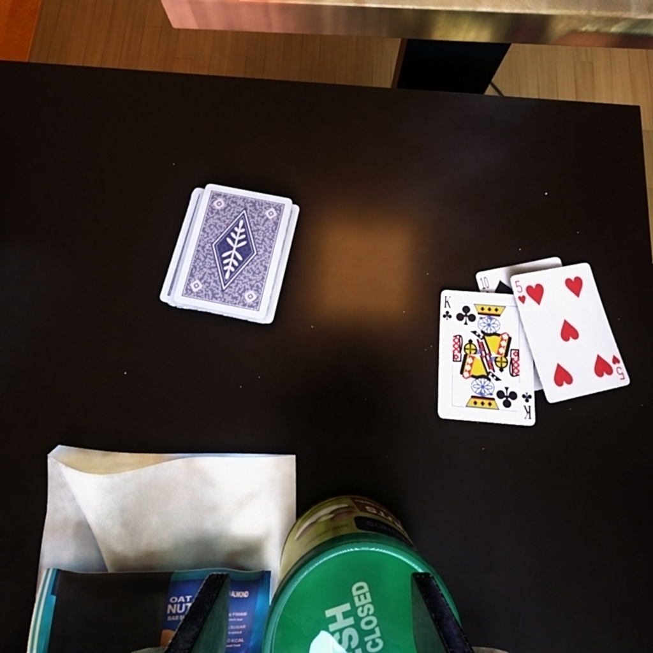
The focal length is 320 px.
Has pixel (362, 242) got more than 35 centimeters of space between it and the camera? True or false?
false

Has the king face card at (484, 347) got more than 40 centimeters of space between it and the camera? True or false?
false

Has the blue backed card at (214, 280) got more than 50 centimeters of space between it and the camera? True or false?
false

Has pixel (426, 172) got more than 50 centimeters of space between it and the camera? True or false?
false

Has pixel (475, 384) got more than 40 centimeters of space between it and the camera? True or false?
false

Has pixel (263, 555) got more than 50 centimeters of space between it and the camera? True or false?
false

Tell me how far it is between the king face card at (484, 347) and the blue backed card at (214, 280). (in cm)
19.0 centimeters or so.

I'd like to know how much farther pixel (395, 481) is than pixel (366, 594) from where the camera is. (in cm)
Close to 6.8 centimeters.

